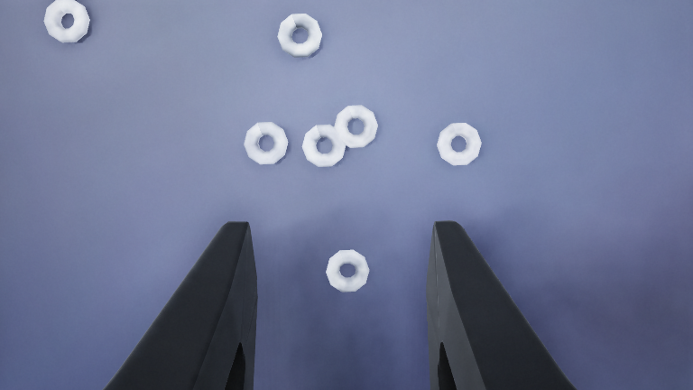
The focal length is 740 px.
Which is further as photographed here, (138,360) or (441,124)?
(441,124)

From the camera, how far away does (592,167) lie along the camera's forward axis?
11.2cm

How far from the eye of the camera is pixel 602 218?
11.2 cm

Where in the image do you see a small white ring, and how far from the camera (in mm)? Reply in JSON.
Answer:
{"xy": [335, 275], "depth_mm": 111}

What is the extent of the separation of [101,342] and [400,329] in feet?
0.152

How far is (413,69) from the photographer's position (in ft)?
0.364

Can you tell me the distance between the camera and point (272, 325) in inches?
4.49

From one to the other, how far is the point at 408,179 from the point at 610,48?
3.6 cm

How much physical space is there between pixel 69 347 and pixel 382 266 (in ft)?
0.165

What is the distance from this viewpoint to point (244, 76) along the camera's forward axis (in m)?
0.111

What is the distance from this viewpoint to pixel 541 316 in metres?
0.114

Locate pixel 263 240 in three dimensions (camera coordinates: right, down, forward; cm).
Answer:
(-1.3, 0.7, 11.3)

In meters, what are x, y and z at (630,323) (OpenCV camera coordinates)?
(0.044, 0.020, 0.114)

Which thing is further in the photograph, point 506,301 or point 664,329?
point 664,329

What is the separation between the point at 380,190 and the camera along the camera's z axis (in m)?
0.112

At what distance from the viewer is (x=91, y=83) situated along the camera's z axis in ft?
0.365

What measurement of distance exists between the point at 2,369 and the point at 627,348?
0.097 metres
